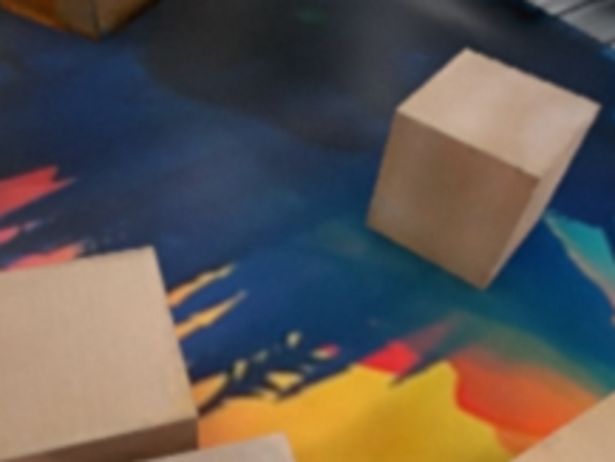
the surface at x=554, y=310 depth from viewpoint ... 0.274 meters.
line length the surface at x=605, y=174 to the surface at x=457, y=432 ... 0.175 meters.
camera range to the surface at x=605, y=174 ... 0.342 meters.
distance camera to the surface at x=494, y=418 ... 0.234 meters.
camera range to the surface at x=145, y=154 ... 0.315 meters.
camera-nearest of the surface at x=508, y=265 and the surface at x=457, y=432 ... The surface at x=457, y=432.
